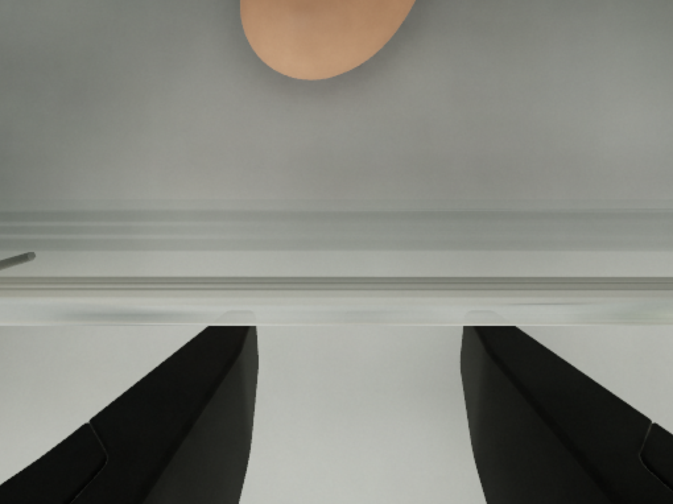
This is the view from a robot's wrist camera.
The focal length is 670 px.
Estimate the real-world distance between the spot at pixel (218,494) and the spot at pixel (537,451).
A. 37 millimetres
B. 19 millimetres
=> A
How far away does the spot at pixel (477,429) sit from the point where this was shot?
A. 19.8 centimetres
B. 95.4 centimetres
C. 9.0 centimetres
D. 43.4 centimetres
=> C
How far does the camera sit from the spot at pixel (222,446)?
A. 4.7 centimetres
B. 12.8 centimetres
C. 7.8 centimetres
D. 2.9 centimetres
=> C
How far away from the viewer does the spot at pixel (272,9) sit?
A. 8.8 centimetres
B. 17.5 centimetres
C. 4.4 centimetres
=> B
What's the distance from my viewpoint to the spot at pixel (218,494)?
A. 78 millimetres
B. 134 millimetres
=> A
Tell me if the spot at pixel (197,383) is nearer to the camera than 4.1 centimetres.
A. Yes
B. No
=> B
